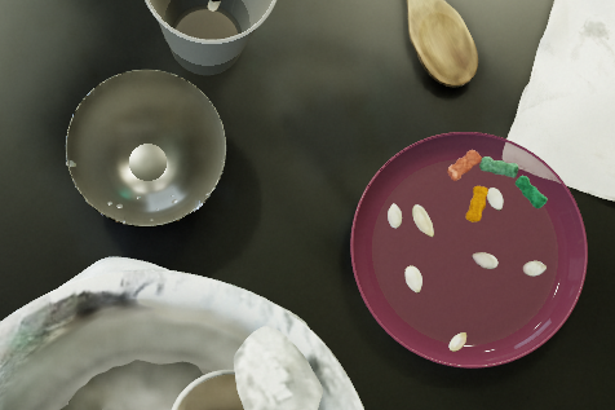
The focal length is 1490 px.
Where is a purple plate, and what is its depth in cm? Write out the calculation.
Position in the image: (514, 321)
Edge pixels: (383, 164), (554, 334)
Size in pixels = √((554 - 383)² + (334 - 164)²) = 241 px
Physical size ≈ 18.8 cm
Depth = focal length · physical size / size in pixels = 1490 · 18.8 / 241 = 116.2 cm
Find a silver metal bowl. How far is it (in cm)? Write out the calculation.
Position in the image: (124, 131)
Edge pixels: (66, 148), (226, 148)
Size in pixels = 226 - 66 = 160 px
Physical size ≈ 12.2 cm
Depth = focal length · physical size / size in pixels = 1490 · 12.2 / 160 = 113.6 cm
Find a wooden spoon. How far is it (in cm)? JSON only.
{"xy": [427, 23], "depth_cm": 120.9}
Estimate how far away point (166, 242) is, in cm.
117.4
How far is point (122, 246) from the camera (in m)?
1.17
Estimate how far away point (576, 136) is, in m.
1.20
